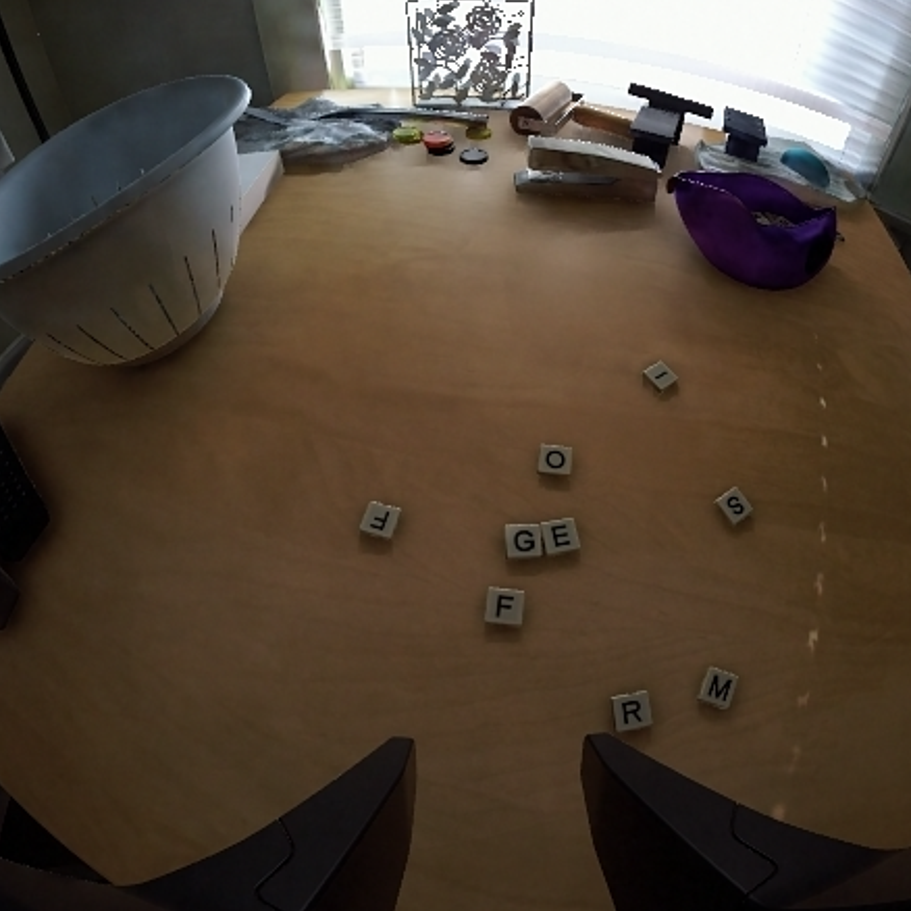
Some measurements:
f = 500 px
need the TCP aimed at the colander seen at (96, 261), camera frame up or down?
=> up
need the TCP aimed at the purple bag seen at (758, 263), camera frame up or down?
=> up
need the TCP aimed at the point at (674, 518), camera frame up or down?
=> up
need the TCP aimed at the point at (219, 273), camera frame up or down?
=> up
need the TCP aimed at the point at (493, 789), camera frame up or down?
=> down
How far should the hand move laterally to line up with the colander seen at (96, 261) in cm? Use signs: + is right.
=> -21.0
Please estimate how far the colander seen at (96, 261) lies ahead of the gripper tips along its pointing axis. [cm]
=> 12.7
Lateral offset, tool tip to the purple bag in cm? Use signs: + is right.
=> 23.4
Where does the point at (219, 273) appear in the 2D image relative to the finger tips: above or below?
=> above
